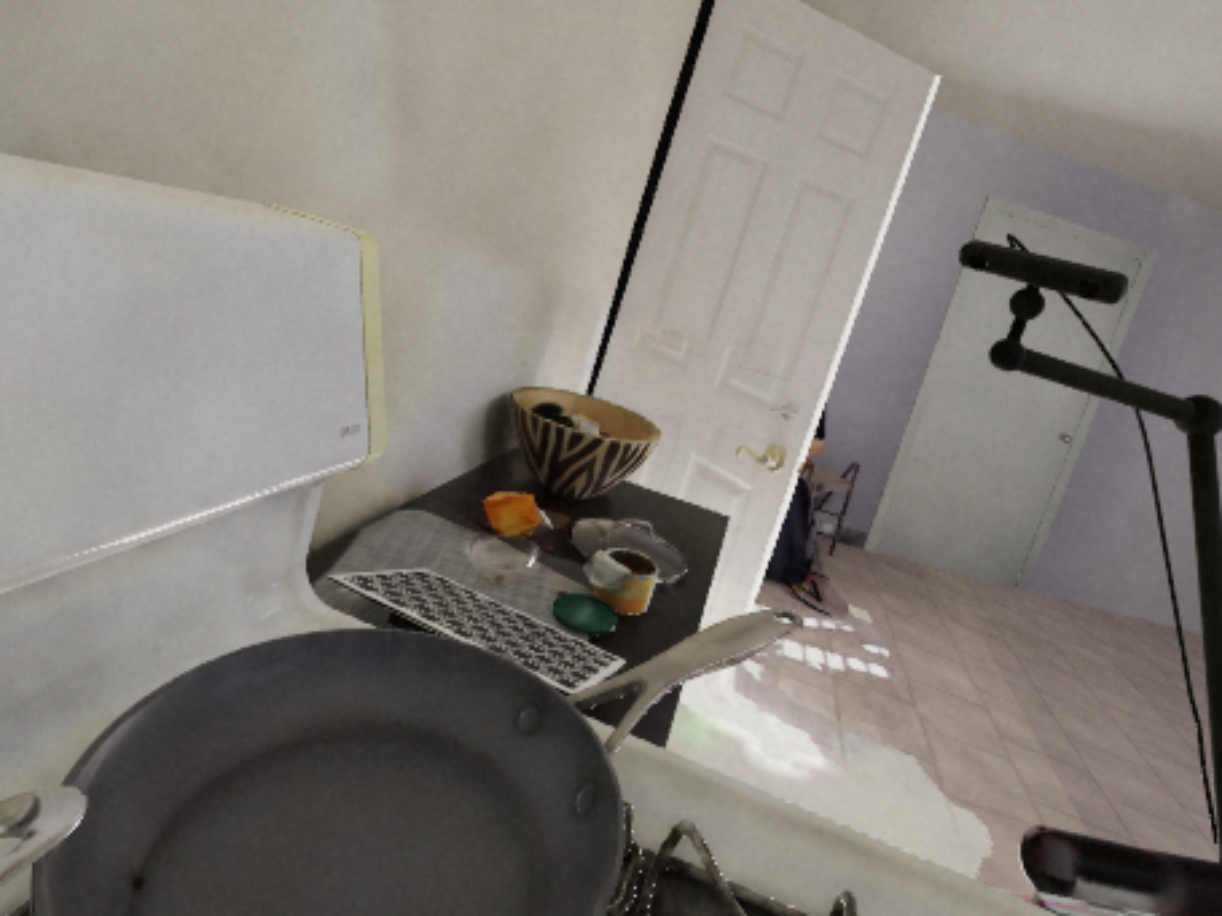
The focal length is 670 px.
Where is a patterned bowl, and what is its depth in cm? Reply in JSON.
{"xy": [597, 471], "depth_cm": 123.6}
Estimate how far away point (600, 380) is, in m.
1.97
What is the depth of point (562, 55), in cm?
112.7
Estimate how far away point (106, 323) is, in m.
0.28
